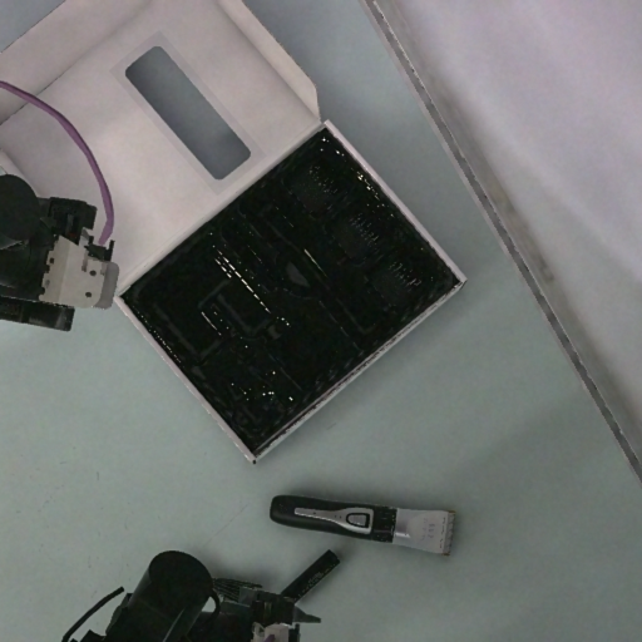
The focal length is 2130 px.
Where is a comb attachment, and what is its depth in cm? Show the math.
Pixel: (316, 192)
Opposite edges: (301, 201), (335, 171)
Apparent size = √((335 − 301)² + (201 − 171)²) = 45 px
Real size ≈ 4.5 cm
Depth = focal length × real size / apparent size = 2130 × 4.5 / 45 = 213.0 cm
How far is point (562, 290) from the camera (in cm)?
213.5
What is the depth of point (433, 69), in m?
2.164
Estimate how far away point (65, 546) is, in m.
2.087
